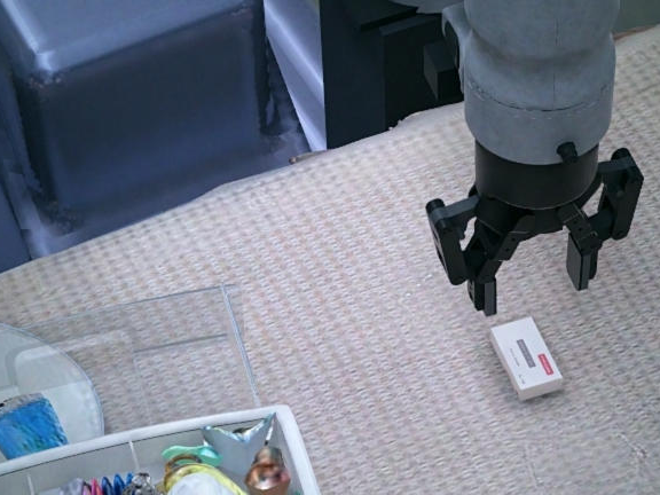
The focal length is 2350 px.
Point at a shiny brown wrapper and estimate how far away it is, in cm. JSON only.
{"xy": [267, 478], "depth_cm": 126.7}
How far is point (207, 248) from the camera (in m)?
1.662
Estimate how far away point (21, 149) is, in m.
1.840
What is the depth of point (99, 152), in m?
1.830
